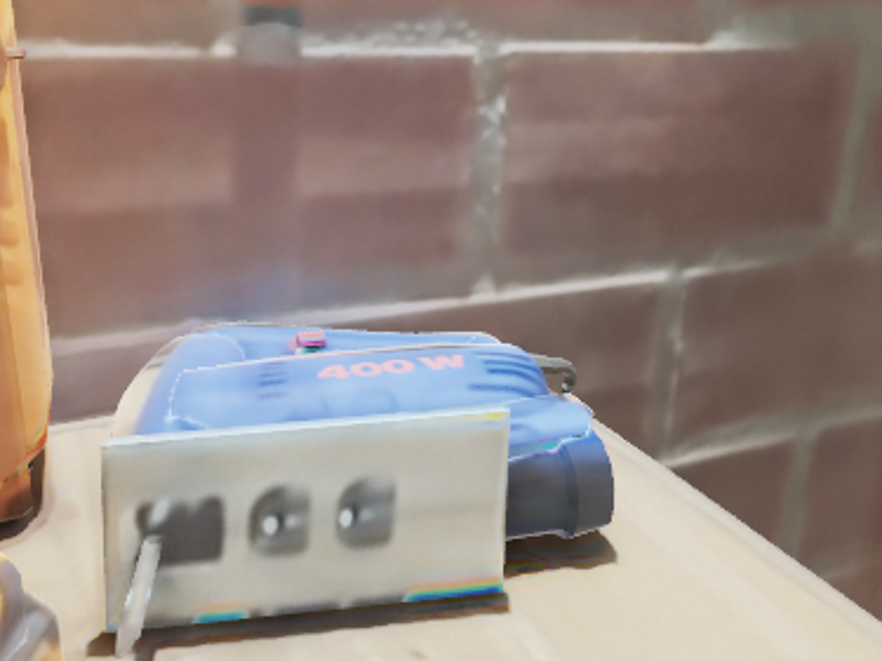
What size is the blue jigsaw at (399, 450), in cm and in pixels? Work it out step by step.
Actual size ≈ 19.3 cm
Edge pixels: (101, 502), (592, 417)
Size in pixels = √((592 − 101)² + (502 − 417)²) = 498 px
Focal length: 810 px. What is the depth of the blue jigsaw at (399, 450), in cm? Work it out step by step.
Depth = focal length × actual size ÷ size in pixels = 810 × 19.3 ÷ 498 = 31.4 cm
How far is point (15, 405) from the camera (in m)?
0.331
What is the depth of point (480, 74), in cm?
47.3
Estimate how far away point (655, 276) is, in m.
0.561
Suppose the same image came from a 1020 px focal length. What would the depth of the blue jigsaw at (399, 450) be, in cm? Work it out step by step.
Depth = focal length × actual size ÷ size in pixels = 1020 × 19.3 ÷ 498 = 39.5 cm
